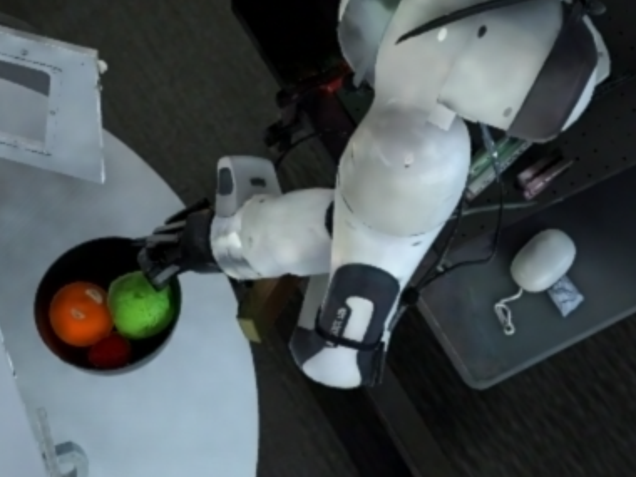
The segment joining the white mouse at 526,268 and the orange fruit at 89,315 has a length of 1.6ft.
The camera's distance to the white mouse at 526,268 comes out to 5.4ft.
The range from the camera to the red toy fruit at 112,347 is 5.3ft.
As far as I can tell, the point at 491,189 is 5.6ft from the camera.
The scene depth at the point at 323,128 is 5.7ft.
Between the orange fruit at 89,315 and the point at 568,51, the nearer to the camera turns out to be the point at 568,51.
From where the picture was taken, the point at 220,198 is about 5.0ft away.
